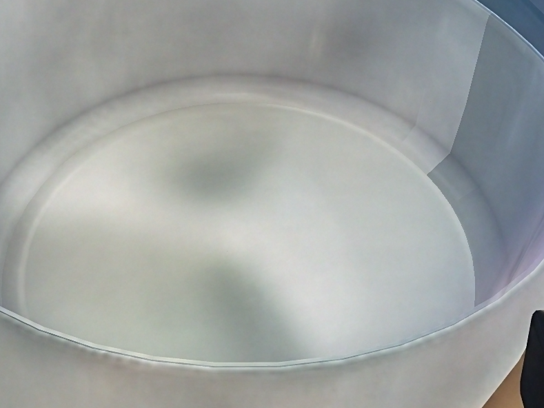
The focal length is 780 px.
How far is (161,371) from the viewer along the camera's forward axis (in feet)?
0.414

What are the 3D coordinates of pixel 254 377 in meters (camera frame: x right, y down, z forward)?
(-0.003, 0.028, 0.126)

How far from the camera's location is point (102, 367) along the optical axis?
0.424ft

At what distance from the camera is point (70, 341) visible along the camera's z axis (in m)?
0.128

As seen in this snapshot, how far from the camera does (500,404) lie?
0.675 feet

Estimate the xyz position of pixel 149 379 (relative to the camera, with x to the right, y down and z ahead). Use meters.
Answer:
(-0.020, 0.029, 0.128)

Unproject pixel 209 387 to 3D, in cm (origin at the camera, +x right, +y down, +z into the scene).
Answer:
(-1.0, 3.1, 12.8)

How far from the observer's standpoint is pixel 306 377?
0.128 metres

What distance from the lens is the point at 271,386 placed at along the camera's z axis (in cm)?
12.8

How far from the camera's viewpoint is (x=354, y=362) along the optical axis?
0.417 ft

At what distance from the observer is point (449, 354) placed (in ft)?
0.451

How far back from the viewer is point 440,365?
0.138m
